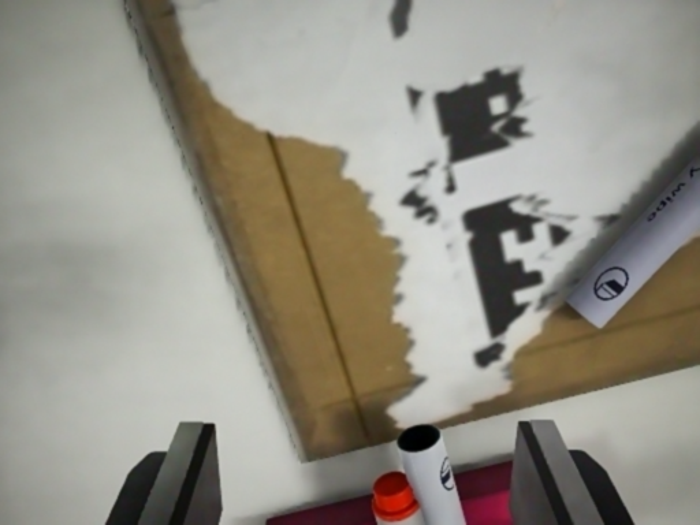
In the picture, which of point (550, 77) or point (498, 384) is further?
point (498, 384)

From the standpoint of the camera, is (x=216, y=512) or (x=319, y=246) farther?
(x=319, y=246)

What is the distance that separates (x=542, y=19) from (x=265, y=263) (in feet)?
0.423

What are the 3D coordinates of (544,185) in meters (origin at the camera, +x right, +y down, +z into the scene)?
(0.071, -0.028, 0.233)

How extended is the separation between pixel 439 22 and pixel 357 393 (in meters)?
0.143

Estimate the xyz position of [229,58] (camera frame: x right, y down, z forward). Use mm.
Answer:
(-41, -69, 217)

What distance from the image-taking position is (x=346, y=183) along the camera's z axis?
23.1 cm

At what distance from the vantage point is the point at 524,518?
12.0 centimetres

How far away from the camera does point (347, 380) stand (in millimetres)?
257

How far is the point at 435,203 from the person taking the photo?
0.234m

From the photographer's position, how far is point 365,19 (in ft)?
0.701

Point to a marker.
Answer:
[445,505]

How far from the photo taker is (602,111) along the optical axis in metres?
0.225

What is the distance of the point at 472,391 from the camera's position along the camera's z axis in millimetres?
260

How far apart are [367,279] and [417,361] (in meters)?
0.041

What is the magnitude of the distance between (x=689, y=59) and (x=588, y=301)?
0.090 meters

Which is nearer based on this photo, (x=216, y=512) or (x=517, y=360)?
(x=216, y=512)

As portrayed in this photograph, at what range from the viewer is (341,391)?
0.849 ft
